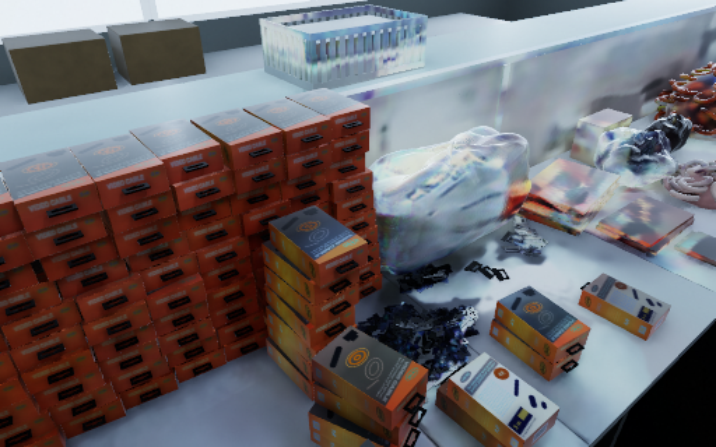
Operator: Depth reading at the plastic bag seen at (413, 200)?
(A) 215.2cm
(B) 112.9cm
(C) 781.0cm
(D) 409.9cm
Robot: (B) 112.9cm
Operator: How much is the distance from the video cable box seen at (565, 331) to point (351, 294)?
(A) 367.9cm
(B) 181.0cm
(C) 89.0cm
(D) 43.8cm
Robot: (D) 43.8cm
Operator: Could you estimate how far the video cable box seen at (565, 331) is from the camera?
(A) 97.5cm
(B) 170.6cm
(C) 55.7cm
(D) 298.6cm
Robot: (A) 97.5cm
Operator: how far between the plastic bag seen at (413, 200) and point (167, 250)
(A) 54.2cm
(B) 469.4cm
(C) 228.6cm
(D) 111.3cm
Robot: (A) 54.2cm
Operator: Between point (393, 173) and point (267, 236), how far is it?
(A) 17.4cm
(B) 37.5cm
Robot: (B) 37.5cm
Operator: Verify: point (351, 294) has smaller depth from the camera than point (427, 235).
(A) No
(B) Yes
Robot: (B) Yes
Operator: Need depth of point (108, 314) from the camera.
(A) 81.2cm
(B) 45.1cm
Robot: (A) 81.2cm
